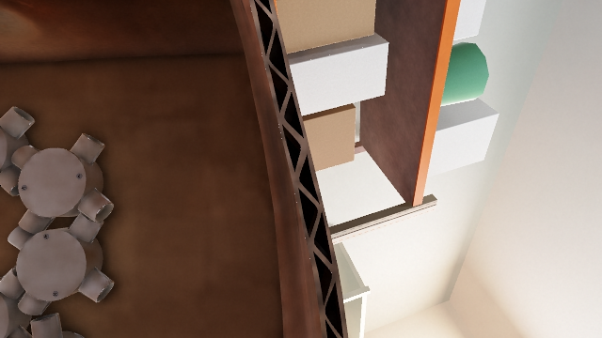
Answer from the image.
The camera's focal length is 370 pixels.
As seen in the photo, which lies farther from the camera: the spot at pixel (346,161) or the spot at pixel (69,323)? spot at pixel (346,161)
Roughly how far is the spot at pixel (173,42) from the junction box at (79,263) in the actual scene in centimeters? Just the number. 21.8
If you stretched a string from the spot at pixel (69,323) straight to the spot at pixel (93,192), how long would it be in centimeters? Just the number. 13.2
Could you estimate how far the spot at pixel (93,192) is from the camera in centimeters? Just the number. 34.1
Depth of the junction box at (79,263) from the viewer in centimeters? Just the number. 32.8
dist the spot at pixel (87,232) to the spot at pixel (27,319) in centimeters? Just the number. 10.5
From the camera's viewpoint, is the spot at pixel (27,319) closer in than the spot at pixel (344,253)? Yes.
